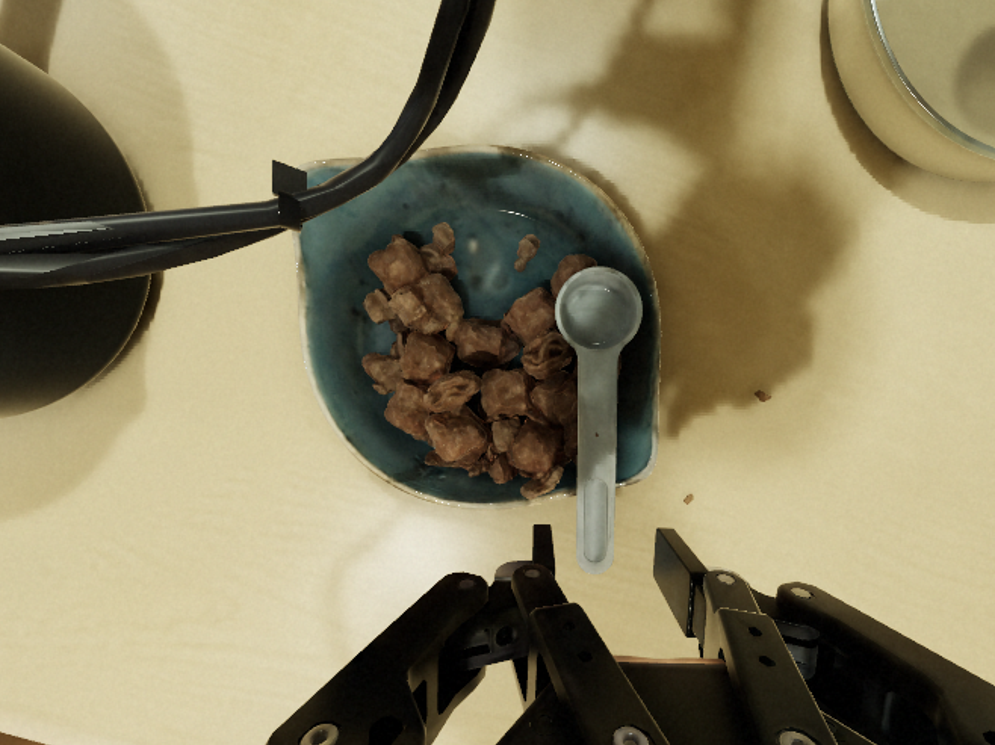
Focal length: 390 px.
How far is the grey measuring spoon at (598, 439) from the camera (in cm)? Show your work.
Physical size ~ 15.3 cm
Opposite edges: (598, 266), (598, 574)
Size in pixels = 574 - 266 = 308 px
Depth = focal length * physical size / size in pixels = 390 * 15.3 / 308 = 19.4 cm
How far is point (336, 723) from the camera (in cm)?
6.3
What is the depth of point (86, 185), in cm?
18.4
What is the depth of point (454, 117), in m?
0.222
